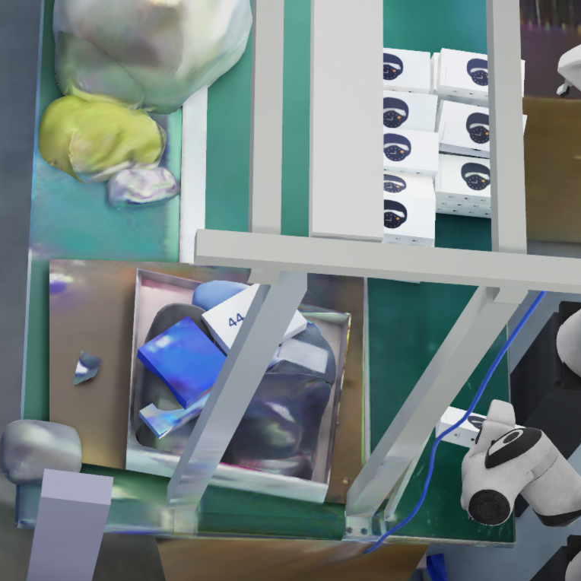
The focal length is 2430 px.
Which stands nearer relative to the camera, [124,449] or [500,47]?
[500,47]

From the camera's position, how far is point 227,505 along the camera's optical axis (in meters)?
4.356

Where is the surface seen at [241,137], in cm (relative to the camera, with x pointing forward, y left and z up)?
(464.7, 9.4, 29.3)

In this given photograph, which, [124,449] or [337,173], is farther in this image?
[124,449]

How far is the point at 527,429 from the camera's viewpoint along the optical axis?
408.1 centimetres

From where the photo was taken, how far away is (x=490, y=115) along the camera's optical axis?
352.2cm

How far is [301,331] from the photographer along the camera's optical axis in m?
4.352

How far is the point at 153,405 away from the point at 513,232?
102.7 centimetres

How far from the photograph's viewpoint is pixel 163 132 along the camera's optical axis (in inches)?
180.28

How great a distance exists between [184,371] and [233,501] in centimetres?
27.5

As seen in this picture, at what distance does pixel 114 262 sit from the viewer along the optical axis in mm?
4480

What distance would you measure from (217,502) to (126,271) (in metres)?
0.464

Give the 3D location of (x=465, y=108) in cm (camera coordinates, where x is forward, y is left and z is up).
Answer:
(454.1, -32.6, 34.0)

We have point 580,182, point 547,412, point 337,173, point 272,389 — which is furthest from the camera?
point 580,182

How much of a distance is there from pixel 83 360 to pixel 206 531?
15.00 inches

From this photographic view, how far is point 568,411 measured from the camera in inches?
185.05

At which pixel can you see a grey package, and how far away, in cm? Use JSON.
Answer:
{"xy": [20, 467], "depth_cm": 428.6}

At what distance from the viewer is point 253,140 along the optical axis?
11.205 feet
